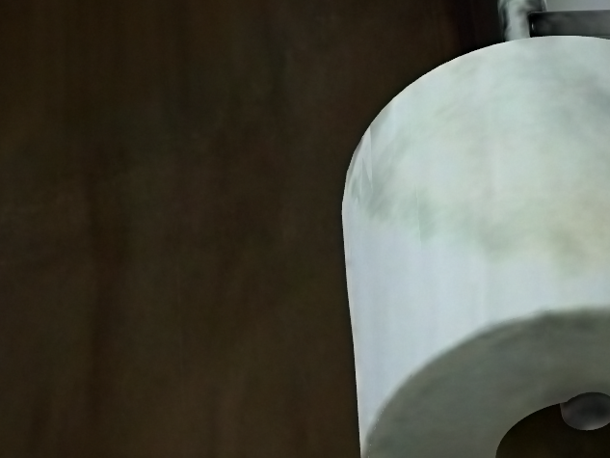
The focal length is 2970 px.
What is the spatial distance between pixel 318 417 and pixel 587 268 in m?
0.703

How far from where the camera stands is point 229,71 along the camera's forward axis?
164.7 cm

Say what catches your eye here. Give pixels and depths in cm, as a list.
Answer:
- toilet paper roll (561, 237): 77.9 cm

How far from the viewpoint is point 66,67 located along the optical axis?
1.648 meters

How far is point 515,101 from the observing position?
0.816 meters

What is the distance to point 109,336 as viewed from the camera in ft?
4.930

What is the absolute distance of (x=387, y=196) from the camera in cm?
82.5

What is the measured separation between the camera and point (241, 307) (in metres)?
1.519

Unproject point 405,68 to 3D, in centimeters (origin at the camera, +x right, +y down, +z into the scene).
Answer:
(5.6, -8.9, 165.1)

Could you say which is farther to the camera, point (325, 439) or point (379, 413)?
point (325, 439)

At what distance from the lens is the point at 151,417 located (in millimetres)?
1464

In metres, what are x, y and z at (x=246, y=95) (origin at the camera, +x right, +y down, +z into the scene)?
(-0.032, -0.073, 1.633)

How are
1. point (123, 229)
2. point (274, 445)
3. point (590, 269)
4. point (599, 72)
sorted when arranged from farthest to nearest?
point (123, 229) → point (274, 445) → point (599, 72) → point (590, 269)

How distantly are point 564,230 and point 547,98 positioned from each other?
0.164 ft

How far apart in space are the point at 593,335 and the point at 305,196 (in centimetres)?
81.3

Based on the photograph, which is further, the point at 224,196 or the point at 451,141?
the point at 224,196

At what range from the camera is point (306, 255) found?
154.6 centimetres

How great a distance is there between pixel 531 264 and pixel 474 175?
39 millimetres
